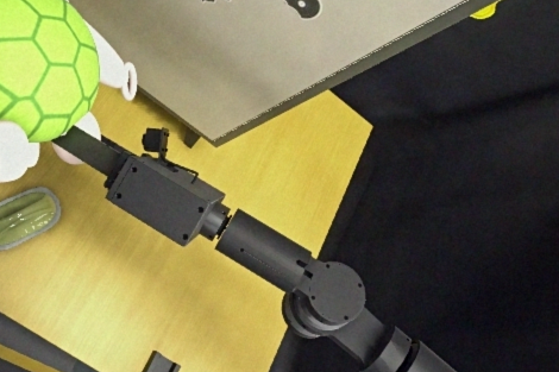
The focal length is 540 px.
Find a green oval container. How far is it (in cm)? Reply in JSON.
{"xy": [13, 228], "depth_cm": 92.3}
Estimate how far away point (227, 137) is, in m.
0.973
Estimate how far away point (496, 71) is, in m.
1.329
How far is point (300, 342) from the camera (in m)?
1.877
